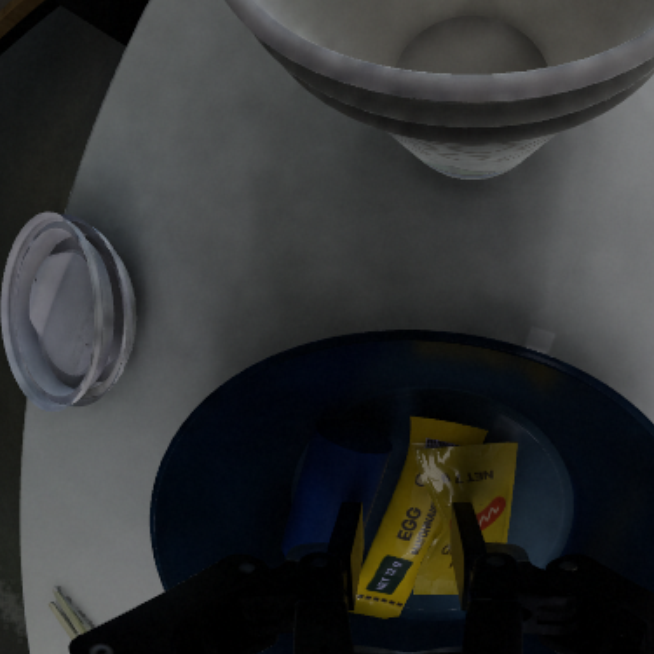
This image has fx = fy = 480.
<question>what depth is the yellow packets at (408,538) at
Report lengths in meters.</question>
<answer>~0.186 meters</answer>
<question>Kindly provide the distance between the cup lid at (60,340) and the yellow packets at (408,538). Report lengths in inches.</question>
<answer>~7.2 inches</answer>
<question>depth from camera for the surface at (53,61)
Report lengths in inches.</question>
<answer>~51.5 inches</answer>
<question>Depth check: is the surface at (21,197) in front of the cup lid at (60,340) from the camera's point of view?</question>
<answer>No</answer>
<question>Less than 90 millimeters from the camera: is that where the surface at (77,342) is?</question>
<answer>No</answer>
